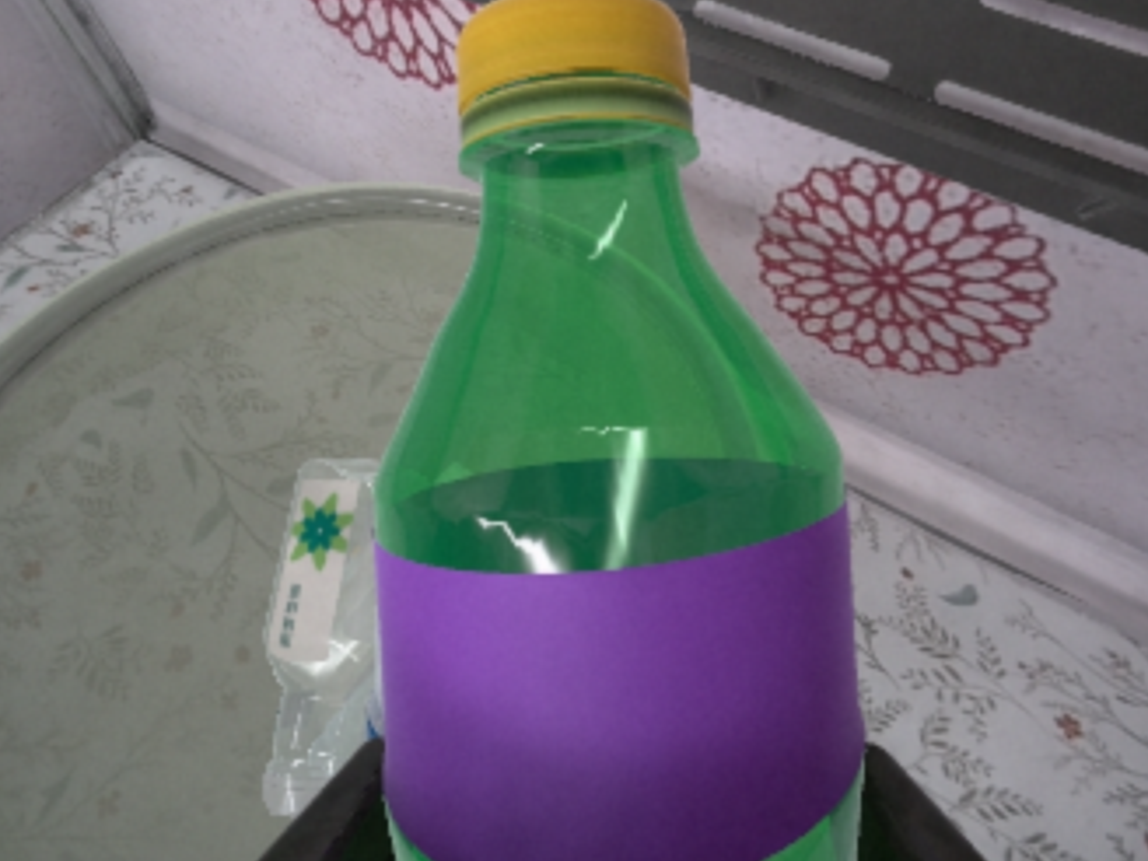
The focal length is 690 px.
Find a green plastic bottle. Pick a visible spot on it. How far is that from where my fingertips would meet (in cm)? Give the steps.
Where the fingertips would meet: pixel (629, 784), depth ≈ 9.1 cm
Green plastic bottle: pixel (547, 782), depth ≈ 6.3 cm
Ahead = object depth − fingertip depth = 6.3 − 9.1 = -2.8 cm
Right of the fingertips ≈ -0.8 cm
Down from the fingertips ≈ -1.8 cm
Total distance = √(ahead² + right² + down²) = √((-2.8)² + (-0.8)² + (-1.8)²) = 3.4 cm
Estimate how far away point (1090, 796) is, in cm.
41.7
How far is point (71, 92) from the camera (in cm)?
67.9
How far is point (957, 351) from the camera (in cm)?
43.7
